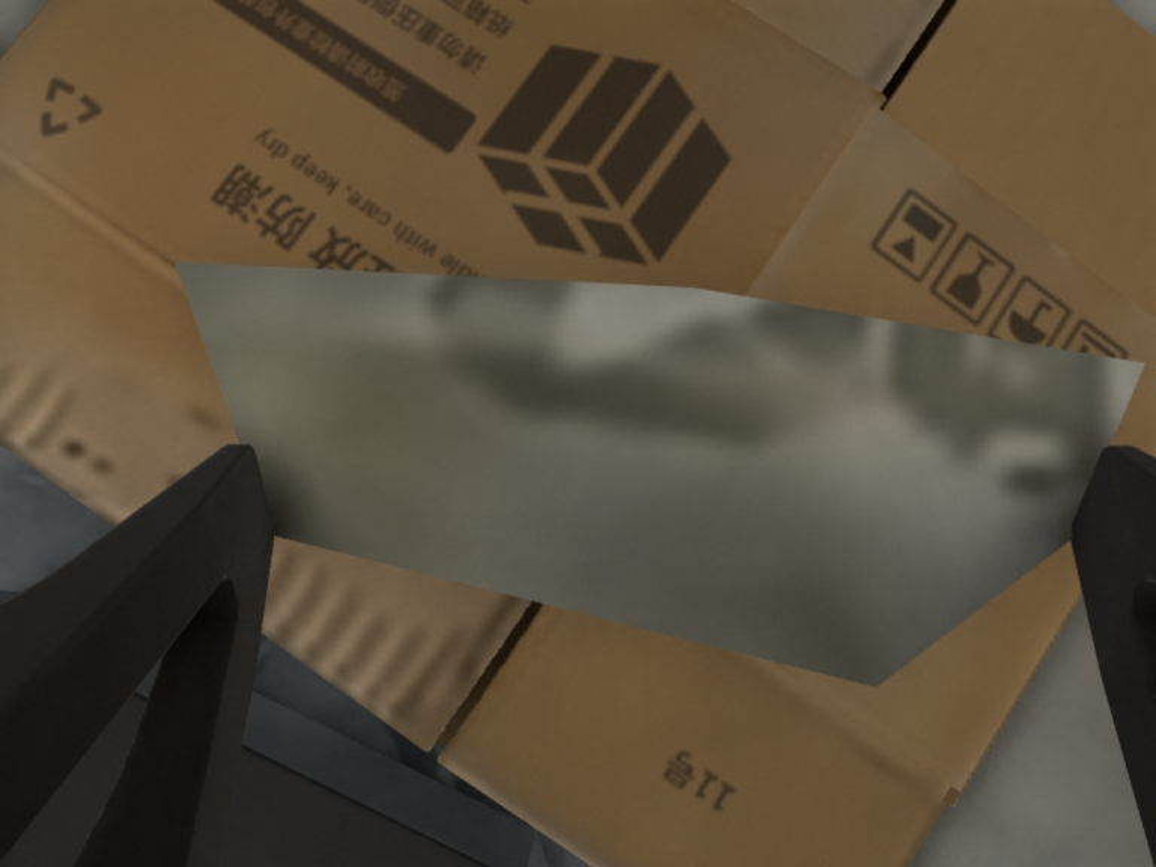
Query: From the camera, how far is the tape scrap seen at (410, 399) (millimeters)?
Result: It's about 130 millimeters away.
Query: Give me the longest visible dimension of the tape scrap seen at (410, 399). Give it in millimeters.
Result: I'd put the tape scrap seen at (410, 399) at 100 millimeters.
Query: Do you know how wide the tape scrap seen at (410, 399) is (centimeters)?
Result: Approximately 4.0 centimeters.
